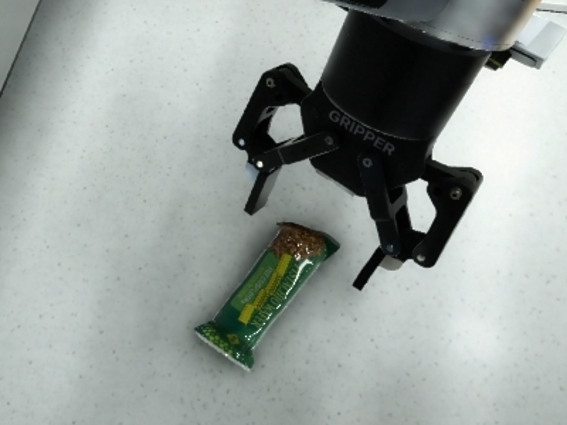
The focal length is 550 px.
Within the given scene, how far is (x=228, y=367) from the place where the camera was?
42.9cm

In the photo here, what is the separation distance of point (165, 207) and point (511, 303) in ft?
0.96

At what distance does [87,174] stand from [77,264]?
85 millimetres

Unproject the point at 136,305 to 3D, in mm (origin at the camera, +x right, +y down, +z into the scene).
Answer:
(-125, 78, 445)

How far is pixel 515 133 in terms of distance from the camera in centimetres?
50.6

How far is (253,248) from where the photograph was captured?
46.5 cm

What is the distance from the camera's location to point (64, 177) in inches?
19.13

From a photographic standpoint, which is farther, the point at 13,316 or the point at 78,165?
the point at 78,165

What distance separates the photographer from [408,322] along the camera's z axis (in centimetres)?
44.6

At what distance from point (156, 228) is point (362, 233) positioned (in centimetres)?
17.6

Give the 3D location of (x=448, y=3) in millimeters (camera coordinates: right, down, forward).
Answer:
(69, -89, 248)

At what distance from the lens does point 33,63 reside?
1.738 ft

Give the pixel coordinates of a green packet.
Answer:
(245, 318)

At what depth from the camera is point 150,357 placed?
0.43m

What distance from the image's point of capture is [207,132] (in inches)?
19.84

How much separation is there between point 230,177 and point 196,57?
0.13 metres
